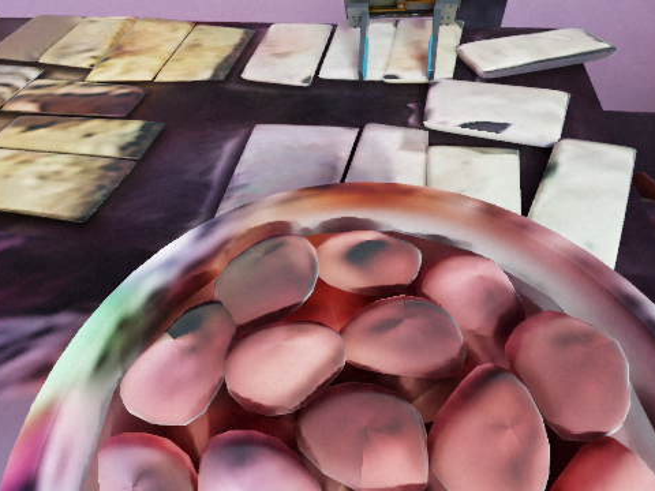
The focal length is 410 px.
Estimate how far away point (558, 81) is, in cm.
51.2
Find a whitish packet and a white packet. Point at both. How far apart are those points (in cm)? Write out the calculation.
Whitish packet: at (284, 56), depth ~ 56.4 cm
White packet: at (475, 101), depth ~ 46.0 cm
Gap in the image plane ~ 24.2 cm
Depth gap = 56.4 - 46.0 = 10.4 cm
Distance = sqrt(gap in the image plane**2 + depth gap**2) = sqrt(24.2**2 + 10.4**2) = 26.3 cm
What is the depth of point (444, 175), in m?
0.38
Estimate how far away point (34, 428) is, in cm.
15.4
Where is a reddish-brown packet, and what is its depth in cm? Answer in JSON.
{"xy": [96, 100], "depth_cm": 52.7}
